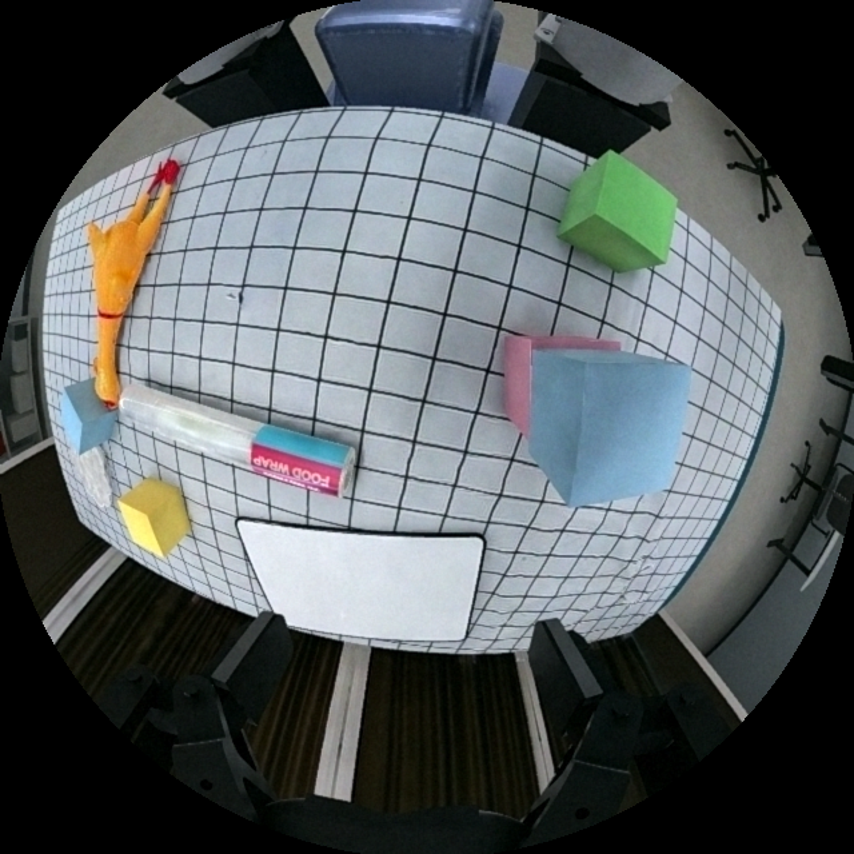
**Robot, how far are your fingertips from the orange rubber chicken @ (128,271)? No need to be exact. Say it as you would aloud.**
Forty-two centimetres

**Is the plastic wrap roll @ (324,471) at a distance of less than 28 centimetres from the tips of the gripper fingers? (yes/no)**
Yes

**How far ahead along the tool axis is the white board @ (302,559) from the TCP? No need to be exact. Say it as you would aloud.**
Twenty-two centimetres

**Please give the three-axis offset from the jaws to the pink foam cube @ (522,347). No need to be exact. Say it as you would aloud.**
Seven centimetres to the right, twelve centimetres up, eleven centimetres forward

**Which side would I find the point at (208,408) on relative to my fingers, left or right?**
Left

